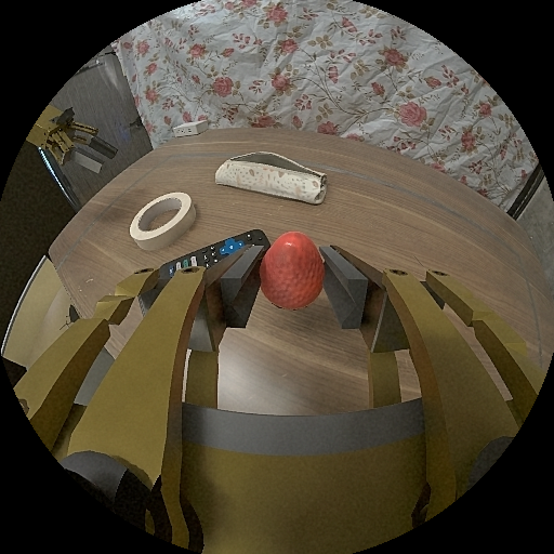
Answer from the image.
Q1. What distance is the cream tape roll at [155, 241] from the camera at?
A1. 241 mm

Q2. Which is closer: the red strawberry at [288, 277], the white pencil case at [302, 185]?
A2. The red strawberry

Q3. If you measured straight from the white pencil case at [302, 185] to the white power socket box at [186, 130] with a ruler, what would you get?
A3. 665 mm

